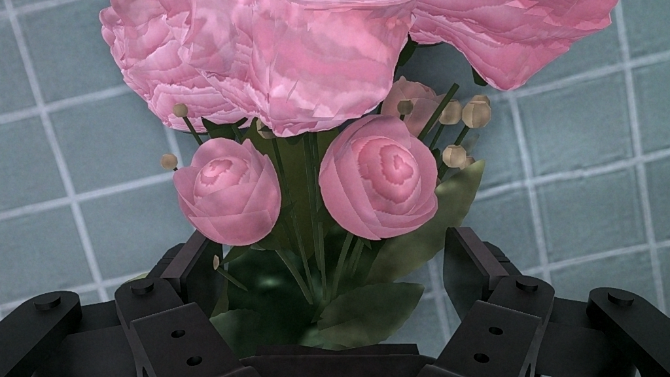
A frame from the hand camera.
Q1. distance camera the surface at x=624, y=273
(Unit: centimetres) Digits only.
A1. 20.5

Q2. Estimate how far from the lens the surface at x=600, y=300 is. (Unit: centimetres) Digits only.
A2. 10.2

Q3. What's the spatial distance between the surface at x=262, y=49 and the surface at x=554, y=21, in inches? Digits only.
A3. 2.3

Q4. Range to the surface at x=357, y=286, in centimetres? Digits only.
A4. 16.4

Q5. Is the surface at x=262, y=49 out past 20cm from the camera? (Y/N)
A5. N

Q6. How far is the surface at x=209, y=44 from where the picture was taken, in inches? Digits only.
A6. 3.6

